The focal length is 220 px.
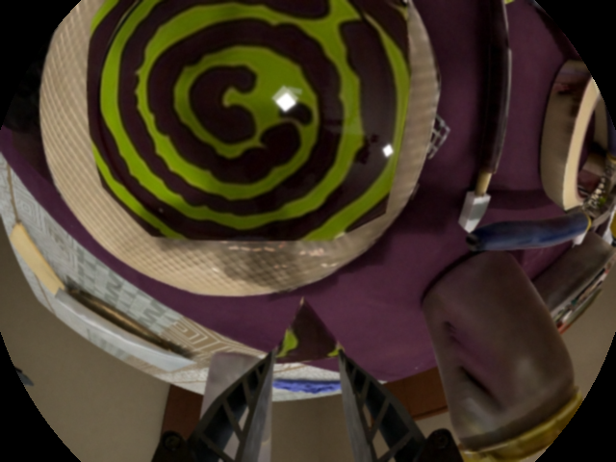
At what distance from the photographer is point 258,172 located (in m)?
0.078

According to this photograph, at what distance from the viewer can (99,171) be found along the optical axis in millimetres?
68

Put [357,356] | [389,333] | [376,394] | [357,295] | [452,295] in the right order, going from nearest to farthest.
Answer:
[376,394], [452,295], [357,295], [389,333], [357,356]

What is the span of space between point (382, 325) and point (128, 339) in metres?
0.294

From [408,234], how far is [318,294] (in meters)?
0.072

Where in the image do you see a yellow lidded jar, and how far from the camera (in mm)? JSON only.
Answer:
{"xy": [508, 333], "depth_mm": 76}

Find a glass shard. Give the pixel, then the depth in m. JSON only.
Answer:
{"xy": [303, 329], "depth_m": 0.082}

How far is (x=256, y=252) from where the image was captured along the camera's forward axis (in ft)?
0.354

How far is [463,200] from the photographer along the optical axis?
10.0 cm

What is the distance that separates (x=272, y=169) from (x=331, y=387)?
0.372 meters

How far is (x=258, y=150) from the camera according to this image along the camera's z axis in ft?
0.238

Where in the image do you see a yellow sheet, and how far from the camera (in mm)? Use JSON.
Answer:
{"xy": [64, 287], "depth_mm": 170}

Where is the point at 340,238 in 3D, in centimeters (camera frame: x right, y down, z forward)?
(1.5, 0.3, 10.5)

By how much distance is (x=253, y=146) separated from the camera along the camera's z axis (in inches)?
2.82

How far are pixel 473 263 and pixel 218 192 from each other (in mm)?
152

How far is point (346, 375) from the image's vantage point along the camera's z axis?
7.3 centimetres

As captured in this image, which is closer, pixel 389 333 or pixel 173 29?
pixel 173 29

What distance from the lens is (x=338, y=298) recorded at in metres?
0.152

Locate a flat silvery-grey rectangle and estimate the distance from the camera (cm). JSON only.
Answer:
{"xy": [80, 312], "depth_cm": 15.6}

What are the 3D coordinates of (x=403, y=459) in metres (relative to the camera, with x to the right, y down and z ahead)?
(0.033, 0.078, 0.042)

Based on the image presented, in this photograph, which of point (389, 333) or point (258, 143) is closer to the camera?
point (258, 143)
